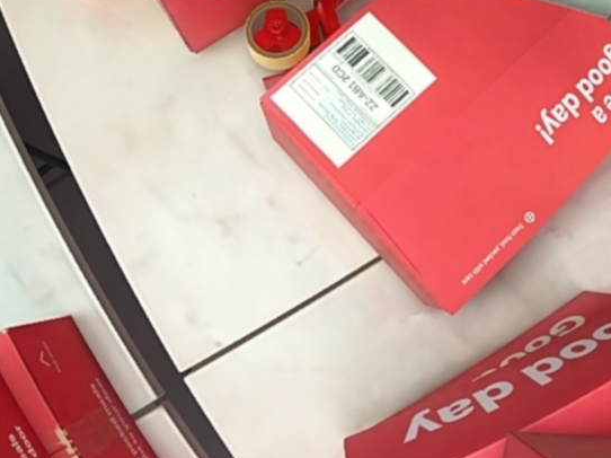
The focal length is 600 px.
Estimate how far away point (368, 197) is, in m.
0.634
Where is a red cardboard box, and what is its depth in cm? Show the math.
Pixel: (384, 107)
Endpoints: (372, 0), (560, 207)
Apparent span = sqrt((560 - 372)**2 + (207 - 0)**2) = 280 px
True span ~ 31.8 cm
Depth = focal length * true span / apparent span = 600 * 31.8 / 280 = 68.1 cm
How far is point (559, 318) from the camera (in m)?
0.743
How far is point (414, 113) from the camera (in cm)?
64.6
